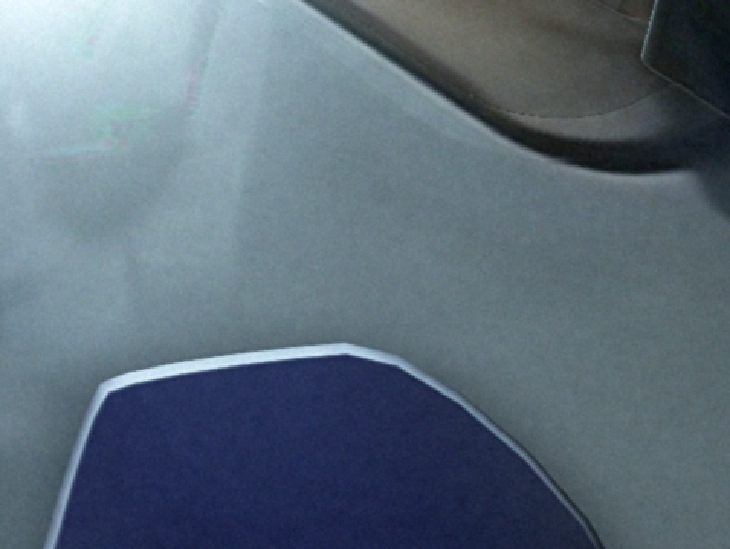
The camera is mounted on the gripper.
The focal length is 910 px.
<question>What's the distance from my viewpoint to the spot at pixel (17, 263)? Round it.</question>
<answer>12 centimetres</answer>
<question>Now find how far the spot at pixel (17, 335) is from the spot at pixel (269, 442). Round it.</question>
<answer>4 centimetres</answer>
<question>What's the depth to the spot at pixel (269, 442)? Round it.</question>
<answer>8 centimetres</answer>
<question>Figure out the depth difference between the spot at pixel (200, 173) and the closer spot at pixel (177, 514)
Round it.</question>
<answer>6 centimetres</answer>
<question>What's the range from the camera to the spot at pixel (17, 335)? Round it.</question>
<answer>11 centimetres</answer>
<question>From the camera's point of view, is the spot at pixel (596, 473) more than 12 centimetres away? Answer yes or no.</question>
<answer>No</answer>
